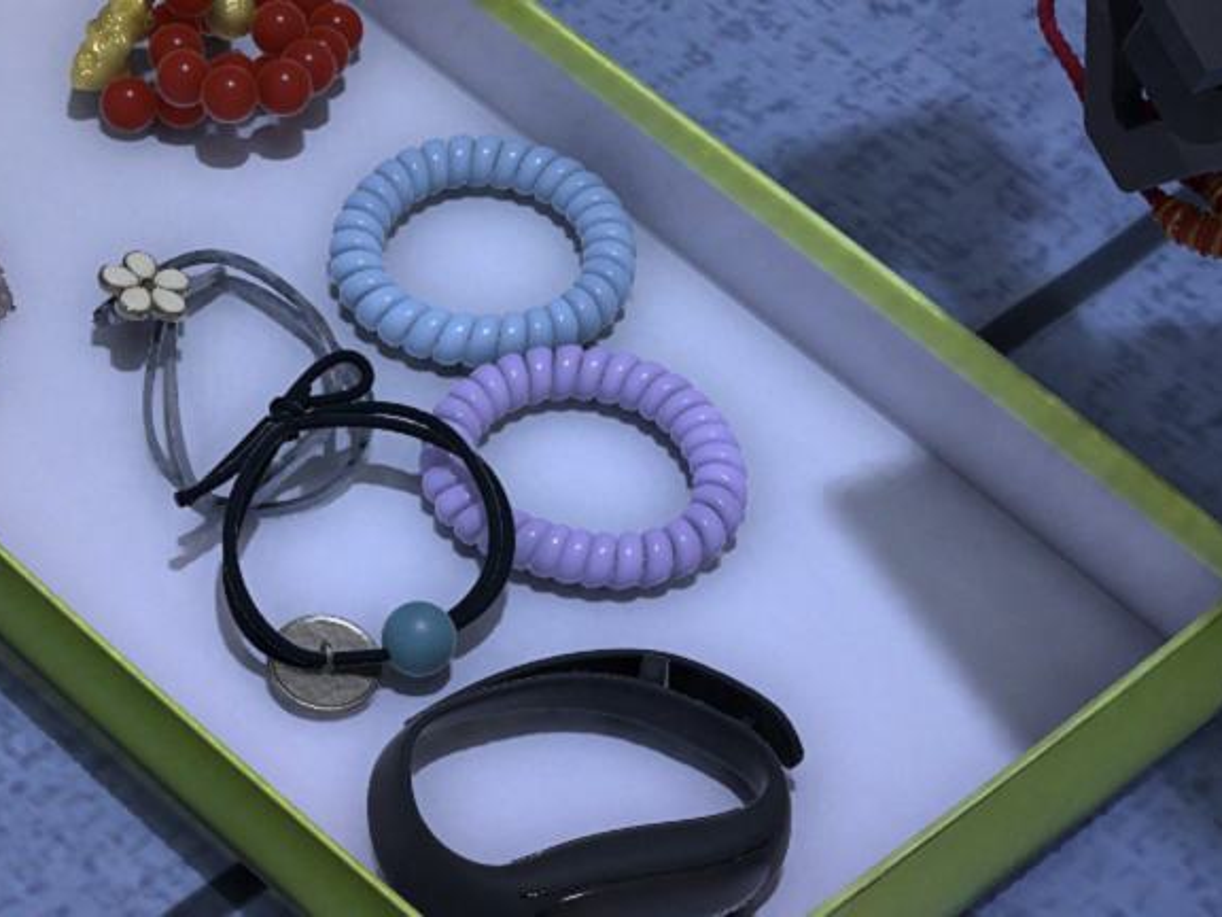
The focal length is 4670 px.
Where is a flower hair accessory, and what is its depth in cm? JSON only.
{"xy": [160, 289], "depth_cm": 81.1}
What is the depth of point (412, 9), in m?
0.871
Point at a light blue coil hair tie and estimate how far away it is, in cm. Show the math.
Location: (618, 251)
Edge pixels: (331, 269), (631, 230)
Size in pixels = sqrt((631 - 331)^2 + (269 - 230)^2) = 303 px
Actual size: about 5.5 cm
Depth = focal length * actual size / size in pixels = 4670 * 5.5 / 303 = 84.8 cm
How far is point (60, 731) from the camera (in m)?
0.761
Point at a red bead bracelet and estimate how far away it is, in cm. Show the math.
Location: (285, 85)
Edge pixels: (72, 65), (347, 65)
Size in pixels = 347 - 72 = 275 px
Actual size: about 5.1 cm
Depth = focal length * actual size / size in pixels = 4670 * 5.1 / 275 = 86.6 cm
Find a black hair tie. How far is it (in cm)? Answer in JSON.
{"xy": [315, 650], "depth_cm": 77.0}
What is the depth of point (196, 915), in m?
0.737
